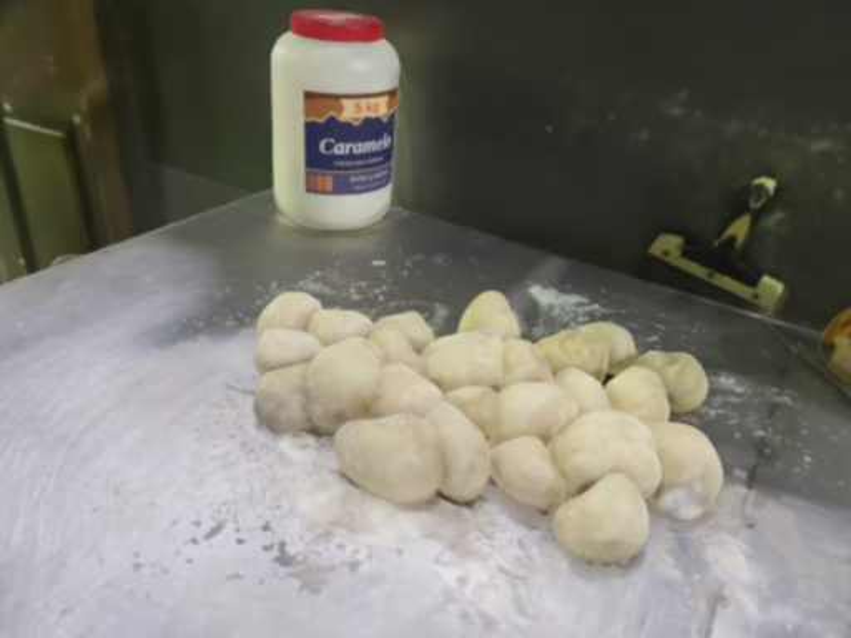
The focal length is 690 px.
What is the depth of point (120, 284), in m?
0.746
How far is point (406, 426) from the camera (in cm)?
48.7
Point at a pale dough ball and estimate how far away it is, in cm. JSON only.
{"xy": [609, 510], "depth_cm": 45.0}
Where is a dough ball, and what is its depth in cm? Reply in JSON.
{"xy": [541, 490], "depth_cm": 47.6}
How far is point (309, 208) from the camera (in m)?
0.881
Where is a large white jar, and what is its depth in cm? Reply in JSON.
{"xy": [316, 85], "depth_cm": 80.2}
